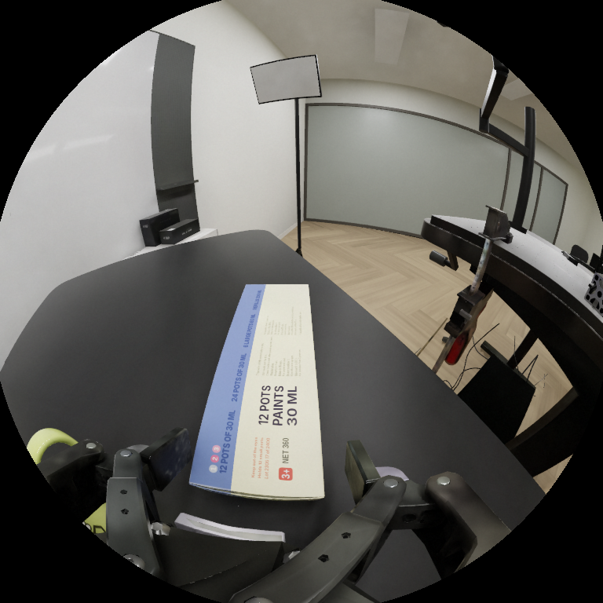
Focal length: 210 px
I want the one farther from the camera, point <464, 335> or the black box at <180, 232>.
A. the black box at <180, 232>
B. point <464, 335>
A
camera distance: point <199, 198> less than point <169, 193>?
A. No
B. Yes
A
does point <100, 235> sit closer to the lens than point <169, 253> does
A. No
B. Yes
A
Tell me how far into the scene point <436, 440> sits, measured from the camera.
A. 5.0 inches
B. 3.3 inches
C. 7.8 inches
A
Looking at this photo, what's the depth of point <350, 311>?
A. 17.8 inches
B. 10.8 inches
B
